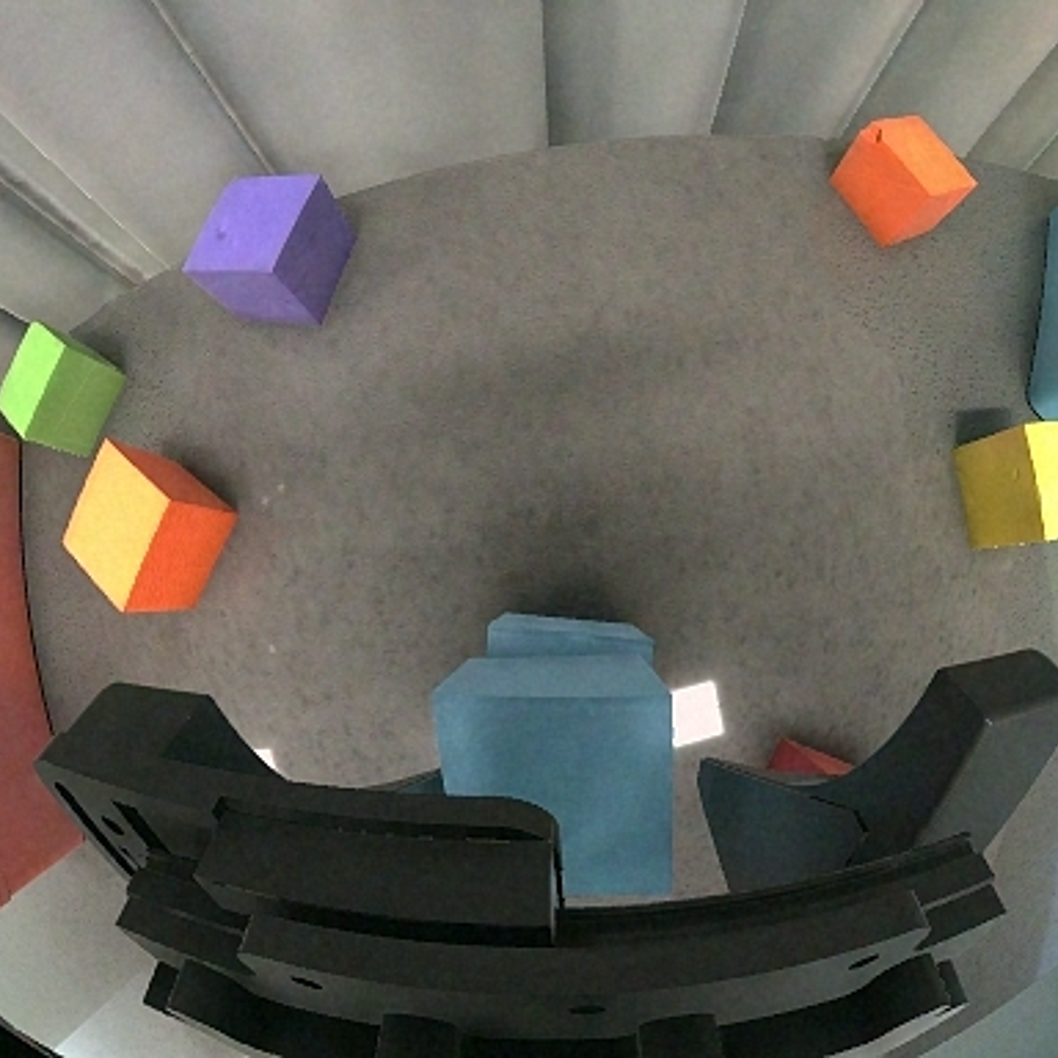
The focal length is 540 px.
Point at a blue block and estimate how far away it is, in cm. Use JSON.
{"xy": [513, 629], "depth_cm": 18.7}
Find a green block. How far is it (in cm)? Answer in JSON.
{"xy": [53, 370], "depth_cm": 19.6}
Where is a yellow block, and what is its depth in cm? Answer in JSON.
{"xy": [1045, 491], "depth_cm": 19.1}
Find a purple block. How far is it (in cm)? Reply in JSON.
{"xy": [271, 241], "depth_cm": 20.0}
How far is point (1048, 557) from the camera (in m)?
0.252
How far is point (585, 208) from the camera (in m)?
0.266
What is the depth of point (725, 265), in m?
0.264
